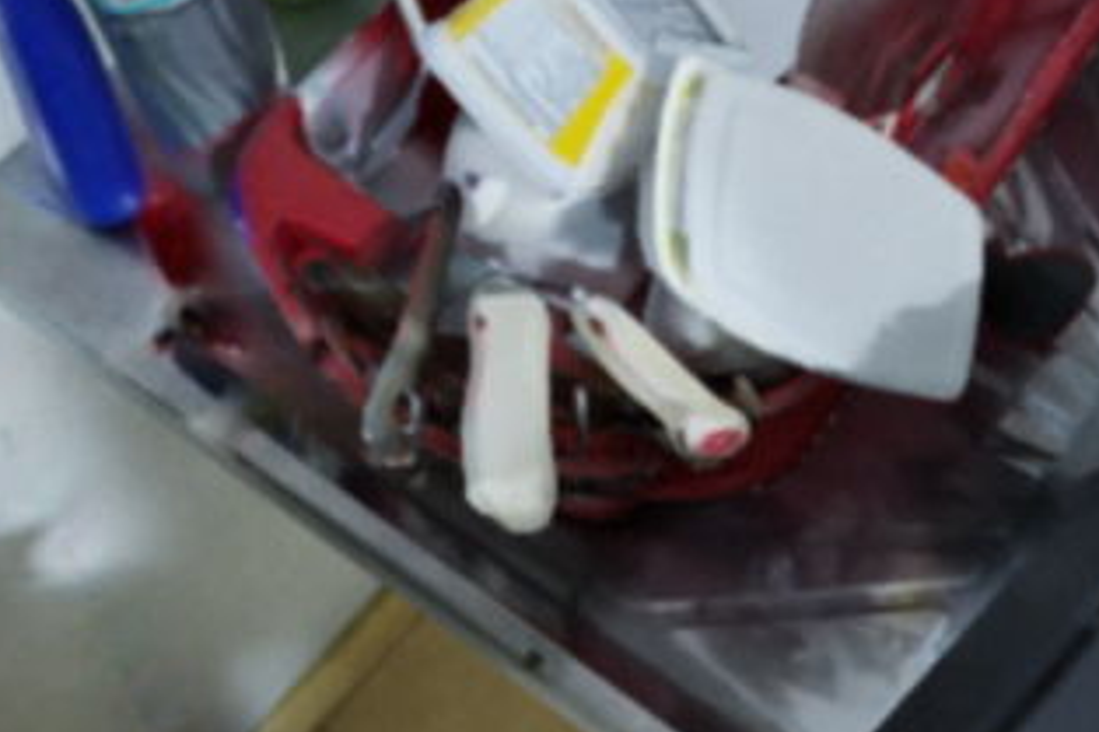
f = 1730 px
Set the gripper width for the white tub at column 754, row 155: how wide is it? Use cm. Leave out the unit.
14.8
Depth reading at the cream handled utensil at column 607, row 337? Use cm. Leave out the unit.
70.9
